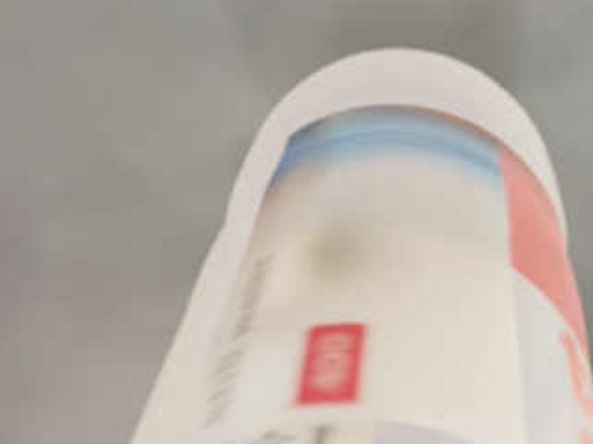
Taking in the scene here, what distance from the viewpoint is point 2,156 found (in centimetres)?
32.6

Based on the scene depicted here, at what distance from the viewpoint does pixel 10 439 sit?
352 millimetres

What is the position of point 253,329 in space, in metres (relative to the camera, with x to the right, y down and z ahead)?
(-0.005, 0.012, 0.154)

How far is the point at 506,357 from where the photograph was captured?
15.0 centimetres

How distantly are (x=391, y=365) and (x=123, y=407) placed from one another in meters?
0.21

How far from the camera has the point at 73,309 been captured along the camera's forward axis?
338mm

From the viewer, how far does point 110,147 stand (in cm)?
32.2

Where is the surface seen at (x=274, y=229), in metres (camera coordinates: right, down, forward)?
(-0.003, 0.001, 0.185)

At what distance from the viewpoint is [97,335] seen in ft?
1.11

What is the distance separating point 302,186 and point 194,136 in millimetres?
126

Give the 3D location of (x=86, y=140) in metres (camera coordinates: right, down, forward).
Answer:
(-0.046, -0.018, 0.322)

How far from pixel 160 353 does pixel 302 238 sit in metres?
0.17

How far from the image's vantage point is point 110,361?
342mm

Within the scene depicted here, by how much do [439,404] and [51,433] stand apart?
0.759ft

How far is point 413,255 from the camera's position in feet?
0.55

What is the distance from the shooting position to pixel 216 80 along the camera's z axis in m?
0.31
